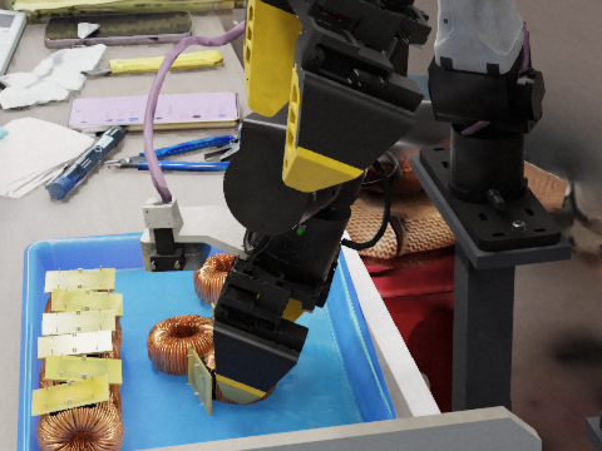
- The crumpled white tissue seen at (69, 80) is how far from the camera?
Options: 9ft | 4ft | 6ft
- 6ft
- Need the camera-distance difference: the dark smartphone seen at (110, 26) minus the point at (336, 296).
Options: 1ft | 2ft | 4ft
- 2ft
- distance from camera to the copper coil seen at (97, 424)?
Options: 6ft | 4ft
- 4ft
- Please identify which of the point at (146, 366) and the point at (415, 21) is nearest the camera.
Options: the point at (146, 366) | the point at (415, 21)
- the point at (415, 21)
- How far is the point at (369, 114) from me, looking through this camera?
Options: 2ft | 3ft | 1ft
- 3ft
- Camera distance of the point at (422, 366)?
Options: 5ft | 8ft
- 8ft
